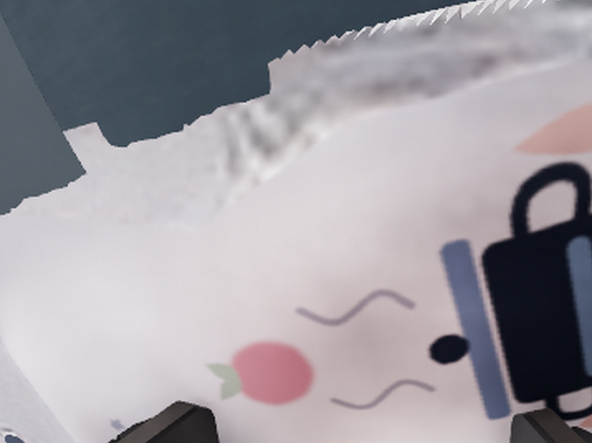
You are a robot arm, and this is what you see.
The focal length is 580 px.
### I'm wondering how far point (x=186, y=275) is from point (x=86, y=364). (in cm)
It's about 3.6cm.

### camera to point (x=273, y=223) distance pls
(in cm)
I'd say 9.7cm.

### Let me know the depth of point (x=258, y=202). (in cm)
Its depth is about 9.8cm.

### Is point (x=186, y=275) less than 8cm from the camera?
no

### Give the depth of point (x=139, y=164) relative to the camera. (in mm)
About 106mm.

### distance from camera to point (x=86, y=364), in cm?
Approximately 11.8cm.

